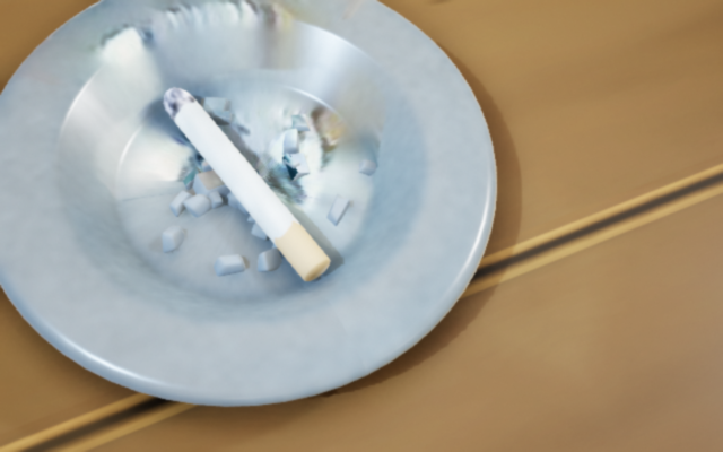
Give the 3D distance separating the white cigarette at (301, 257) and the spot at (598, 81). 11.1 cm
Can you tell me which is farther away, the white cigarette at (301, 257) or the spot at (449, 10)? the spot at (449, 10)
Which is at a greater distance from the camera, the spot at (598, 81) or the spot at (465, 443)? the spot at (598, 81)
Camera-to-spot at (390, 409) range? 18.9 cm
